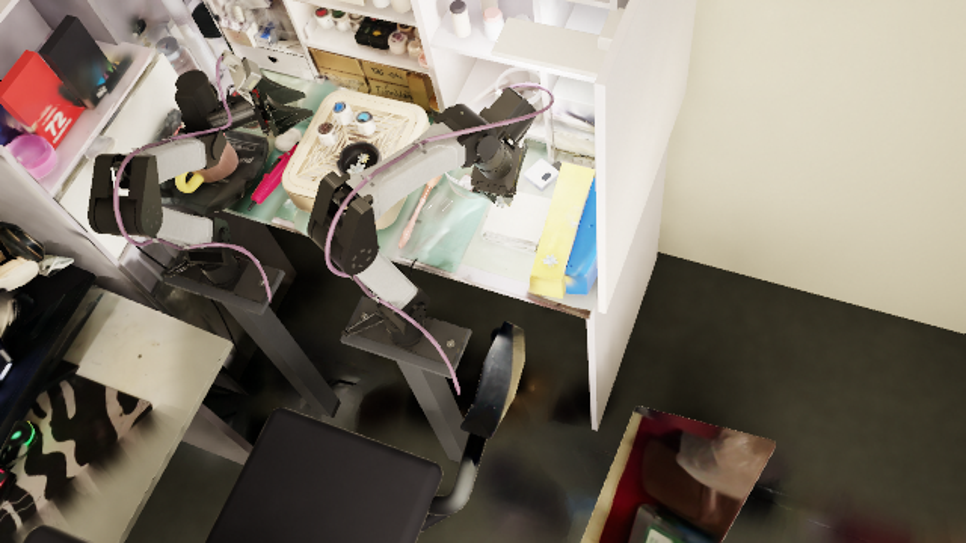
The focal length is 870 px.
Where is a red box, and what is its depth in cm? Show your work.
Location: (36, 103)
Opposite edges: (10, 69), (69, 128)
Apparent size = sqrt((69 - 10)^2 + (128 - 69)^2) = 83 px
True size: about 15.1 cm
Distance from the camera = focal length * true size / apparent size = 870 * 15.1 / 83 = 158.3 cm
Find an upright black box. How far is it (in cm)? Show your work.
Location: (80, 59)
Opposite edges: (54, 31), (105, 92)
Apparent size = sqrt((105 - 54)^2 + (92 - 31)^2) = 80 px
True size: about 15.1 cm
Distance from the camera = focal length * true size / apparent size = 870 * 15.1 / 80 = 164.2 cm
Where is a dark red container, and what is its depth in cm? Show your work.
Location: (707, 475)
Opposite edges: (611, 465), (737, 515)
Apparent size = sqrt((737 - 611)^2 + (515 - 465)^2) = 136 px
True size: about 25.6 cm
Distance from the camera = focal length * true size / apparent size = 870 * 25.6 / 136 = 163.8 cm
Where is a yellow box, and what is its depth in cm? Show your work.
Location: (566, 228)
Opposite edges: (544, 295), (578, 166)
Apparent size = sqrt((578 - 544)^2 + (295 - 166)^2) = 133 px
True size: about 26.1 cm
Distance from the camera = focal length * true size / apparent size = 870 * 26.1 / 133 = 170.7 cm
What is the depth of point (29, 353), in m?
1.665
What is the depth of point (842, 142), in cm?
180.8
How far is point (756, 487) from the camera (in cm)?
212.6
